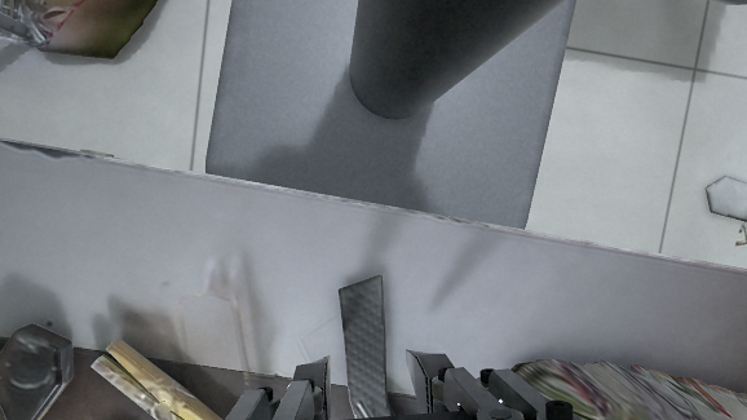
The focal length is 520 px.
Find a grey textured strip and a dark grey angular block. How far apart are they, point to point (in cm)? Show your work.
Grey textured strip: at (362, 330), depth: about 23.7 cm
Dark grey angular block: at (42, 372), depth: about 21.8 cm
Difference in the image plane: about 13.5 cm
Depth difference = 23.7 - 21.8 = 1.9 cm
Straight-line distance = sqrt(difference in the image plane^2 + depth difference^2) = sqrt(13.5^2 + 1.9^2) = 13.6 cm
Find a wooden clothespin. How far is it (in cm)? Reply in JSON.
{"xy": [182, 415], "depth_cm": 22.7}
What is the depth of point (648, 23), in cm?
100.0
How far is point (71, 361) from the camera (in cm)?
22.7
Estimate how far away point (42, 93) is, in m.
0.924
